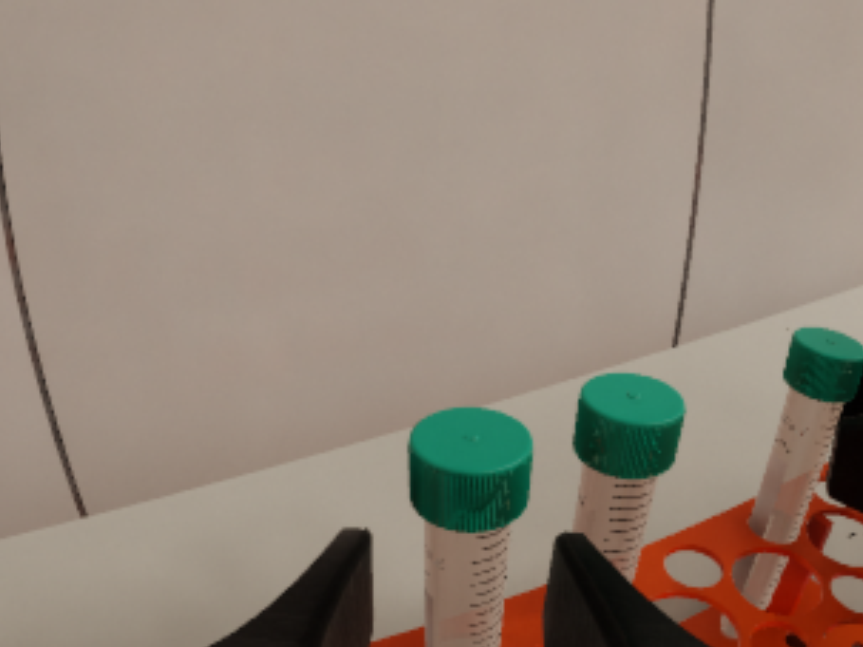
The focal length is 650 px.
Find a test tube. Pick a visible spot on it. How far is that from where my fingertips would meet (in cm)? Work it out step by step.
Where the fingertips would meet: at (461, 569), depth: about 12.0 cm
Test tube: at (471, 574), depth: about 11.7 cm
Forward = object depth - fingertip depth = 11.7 - 12.0 = -0.3 cm
Right of the fingertips: about 0.2 cm
Down from the fingertips: about 0.0 cm
Total distance = sqrt(forward^2 + right^2 + down^2) = sqrt((-0.3)^2 + 0.2^2 + 0.0^2) = 0.4 cm
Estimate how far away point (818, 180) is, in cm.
49.5
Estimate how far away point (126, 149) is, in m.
0.243
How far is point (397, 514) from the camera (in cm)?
27.9
